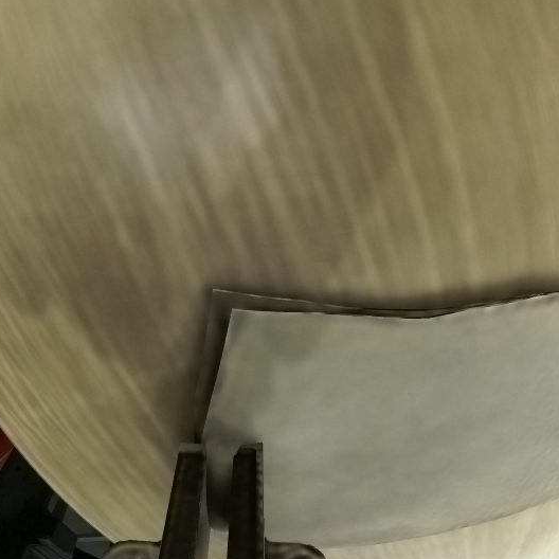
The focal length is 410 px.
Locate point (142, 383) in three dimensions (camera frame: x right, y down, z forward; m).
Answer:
(-0.034, 0.028, 0.099)

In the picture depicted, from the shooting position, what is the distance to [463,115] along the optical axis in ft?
0.242

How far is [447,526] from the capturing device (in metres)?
0.137

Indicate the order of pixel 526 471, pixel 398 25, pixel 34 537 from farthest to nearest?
pixel 34 537 > pixel 526 471 > pixel 398 25

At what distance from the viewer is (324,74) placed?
0.069 m

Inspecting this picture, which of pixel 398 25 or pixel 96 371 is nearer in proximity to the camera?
pixel 398 25

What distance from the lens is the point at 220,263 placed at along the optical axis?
0.279ft

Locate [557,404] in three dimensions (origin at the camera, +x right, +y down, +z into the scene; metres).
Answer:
(0.089, 0.046, 0.111)

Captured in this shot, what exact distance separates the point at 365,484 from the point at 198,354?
67mm

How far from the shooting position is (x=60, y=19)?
6.1 centimetres

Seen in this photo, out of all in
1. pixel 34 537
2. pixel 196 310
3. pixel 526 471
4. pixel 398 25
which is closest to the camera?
pixel 398 25

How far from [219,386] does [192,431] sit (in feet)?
0.085

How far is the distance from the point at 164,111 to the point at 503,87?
7.1 cm

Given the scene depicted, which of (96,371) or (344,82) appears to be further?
(96,371)

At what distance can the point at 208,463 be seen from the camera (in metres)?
0.091

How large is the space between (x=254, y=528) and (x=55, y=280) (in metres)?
0.069

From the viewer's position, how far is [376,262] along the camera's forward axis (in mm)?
87

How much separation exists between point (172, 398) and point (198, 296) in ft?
0.104

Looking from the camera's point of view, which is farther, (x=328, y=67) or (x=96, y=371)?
(x=96, y=371)

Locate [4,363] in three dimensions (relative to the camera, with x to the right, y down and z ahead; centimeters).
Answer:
(-7.5, 2.8, 9.7)

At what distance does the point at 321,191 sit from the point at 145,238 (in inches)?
1.47

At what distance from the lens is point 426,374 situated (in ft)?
0.319

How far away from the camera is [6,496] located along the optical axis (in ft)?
0.570
